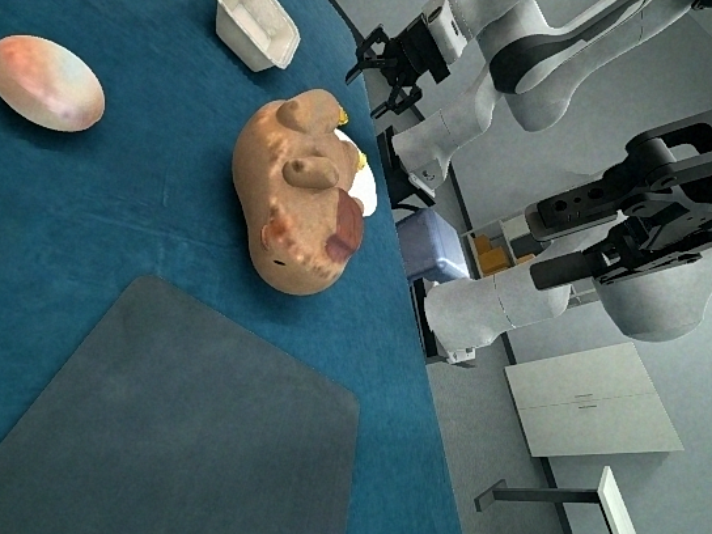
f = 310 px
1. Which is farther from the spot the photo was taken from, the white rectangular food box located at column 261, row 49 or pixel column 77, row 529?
The white rectangular food box located at column 261, row 49
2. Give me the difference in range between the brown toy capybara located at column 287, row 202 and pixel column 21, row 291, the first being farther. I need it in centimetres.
~10.1 centimeters
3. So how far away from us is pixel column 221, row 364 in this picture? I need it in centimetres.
~28.3 centimeters
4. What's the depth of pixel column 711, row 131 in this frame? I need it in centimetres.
~13.3 centimeters
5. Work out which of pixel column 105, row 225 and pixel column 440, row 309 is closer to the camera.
Pixel column 105, row 225
